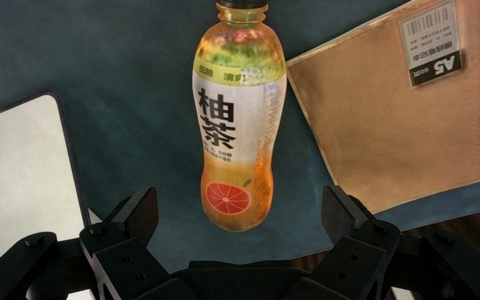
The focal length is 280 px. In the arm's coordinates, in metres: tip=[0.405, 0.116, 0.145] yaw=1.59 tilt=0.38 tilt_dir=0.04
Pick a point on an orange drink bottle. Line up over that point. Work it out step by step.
Orange drink bottle: at (246, 130)
Spot straight below the gripper: (238, 139)
Gap right in the image ≈ 0.006 m
Gap up in the image ≈ 0.007 m
Image right, in the arm's axes = (cos(yaw), sin(yaw)) = (cos(1.59), sin(1.59)) = (-0.019, 1.000)
Image up, in the arm's axes = (-sin(yaw), cos(yaw)) = (-1.000, -0.019)
Move = gap right × image right + gap up × image up = 0.006 × (-0.019, 1.000) + 0.007 × (-1.000, -0.019) = (-0.007, 0.006) m
New position = tip + move = (0.405, 0.116) + (-0.007, 0.006) = (0.398, 0.122) m
Length of the move = √((-0.007)² + 0.006²) = 0.009 m
Lined up already (within 0.02 m)? 0.009 < 0.02, so yes
